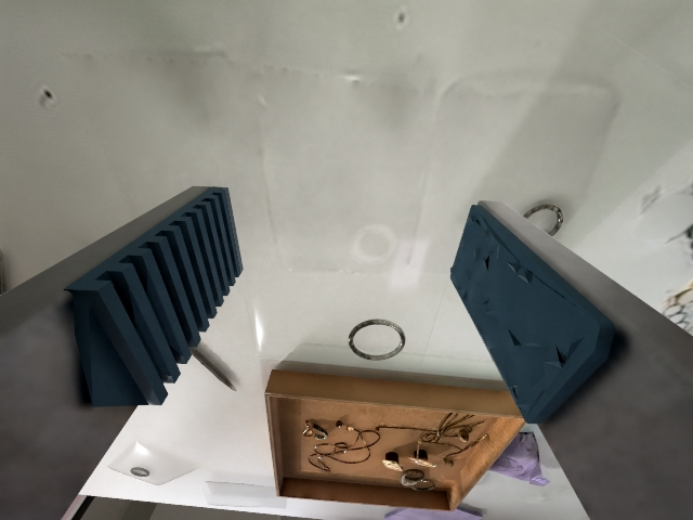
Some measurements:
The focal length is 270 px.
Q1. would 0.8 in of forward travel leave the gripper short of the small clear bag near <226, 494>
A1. Yes

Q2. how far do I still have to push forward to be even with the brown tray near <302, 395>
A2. 1.2 in

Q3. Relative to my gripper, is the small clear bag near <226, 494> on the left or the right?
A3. Left

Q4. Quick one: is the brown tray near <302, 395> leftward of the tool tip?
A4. Yes

